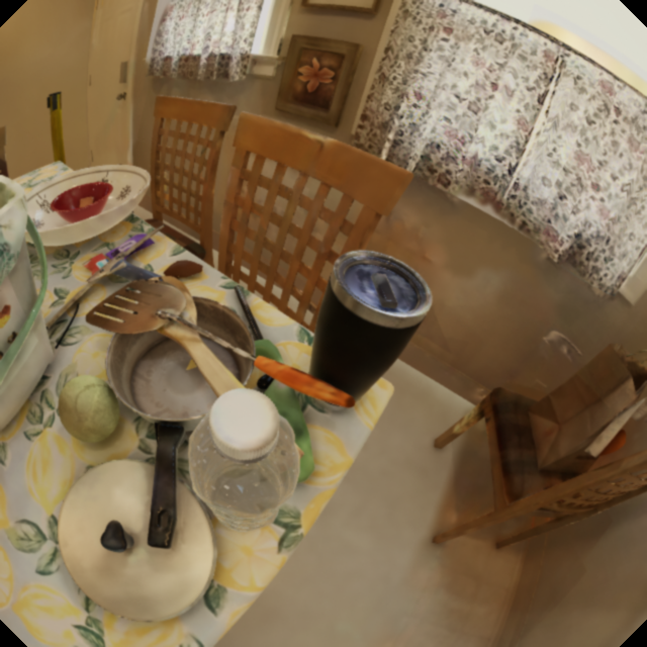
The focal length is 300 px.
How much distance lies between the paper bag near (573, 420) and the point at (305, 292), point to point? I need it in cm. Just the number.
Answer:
82.8
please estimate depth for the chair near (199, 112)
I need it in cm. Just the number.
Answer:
76.9
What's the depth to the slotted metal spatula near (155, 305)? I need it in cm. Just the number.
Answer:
30.2
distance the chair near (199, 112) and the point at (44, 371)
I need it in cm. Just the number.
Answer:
91.3
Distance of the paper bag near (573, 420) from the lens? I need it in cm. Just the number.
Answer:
62.5
